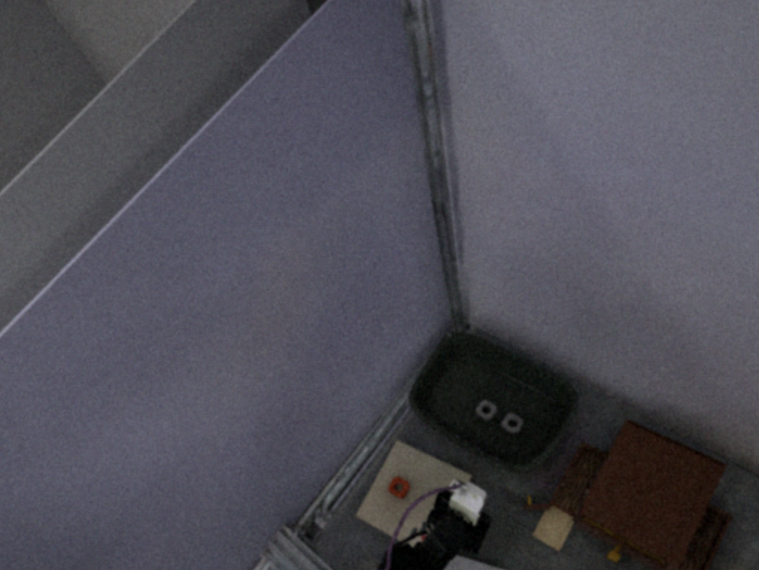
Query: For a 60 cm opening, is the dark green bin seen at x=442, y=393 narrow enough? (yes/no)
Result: yes
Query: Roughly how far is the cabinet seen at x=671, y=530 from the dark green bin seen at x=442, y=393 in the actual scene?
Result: ~55.4 cm
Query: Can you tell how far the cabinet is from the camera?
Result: ~98.9 cm
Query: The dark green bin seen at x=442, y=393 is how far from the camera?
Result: ~134.6 cm
